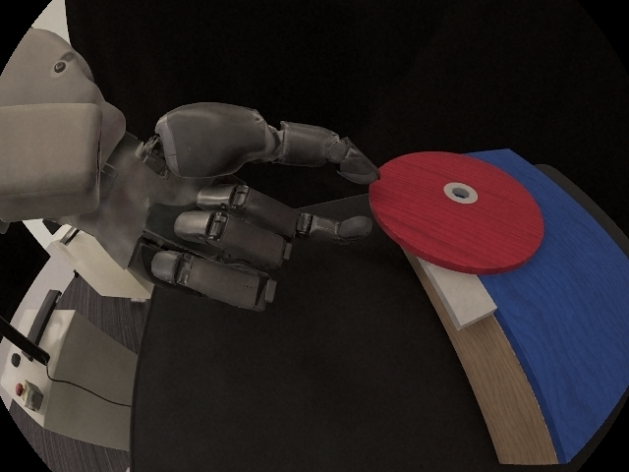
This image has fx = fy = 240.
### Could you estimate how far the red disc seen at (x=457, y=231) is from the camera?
4.5 inches.

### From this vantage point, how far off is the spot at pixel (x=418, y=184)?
5.9 inches.

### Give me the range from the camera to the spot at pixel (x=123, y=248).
3.7 inches.

